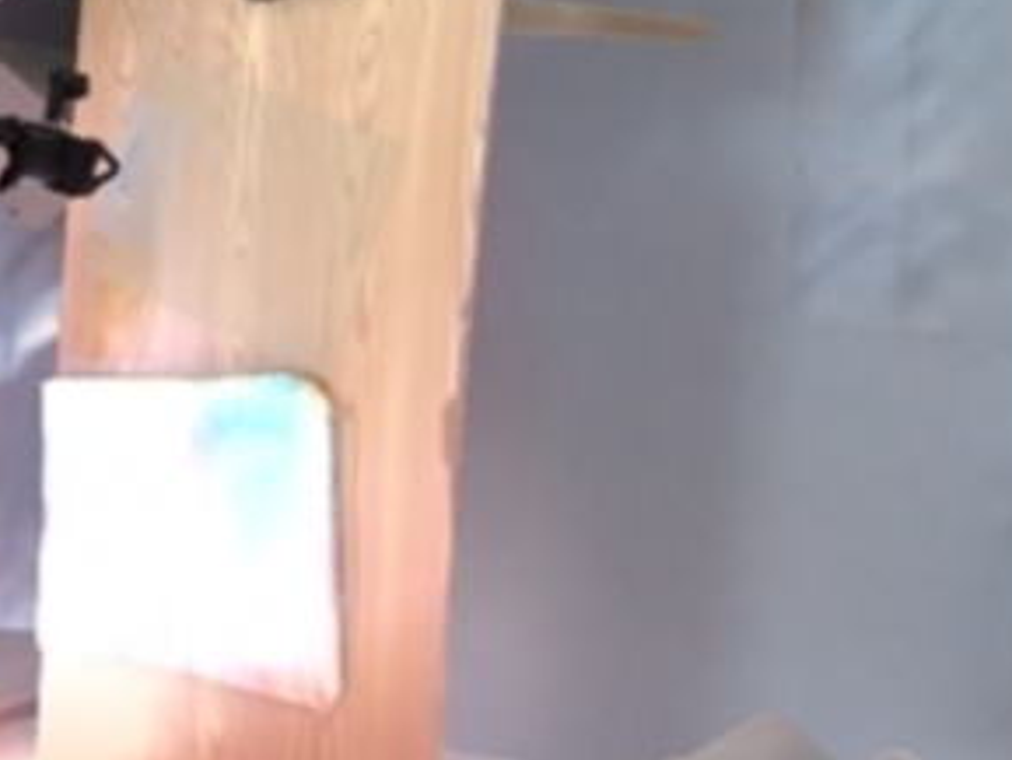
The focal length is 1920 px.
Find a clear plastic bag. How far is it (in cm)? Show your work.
Location: (197, 215)
Edges: (197, 321), (280, 95)
Apparent span = √((280 - 197)² + (321 - 95)²) = 241 px
Physical span ≈ 28.5 cm
Depth = focal length × physical span / apparent span = 1920 × 28.5 / 241 = 227.1 cm
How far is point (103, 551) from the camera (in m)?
2.36
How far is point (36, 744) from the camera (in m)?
2.45
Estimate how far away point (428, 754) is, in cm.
212.0
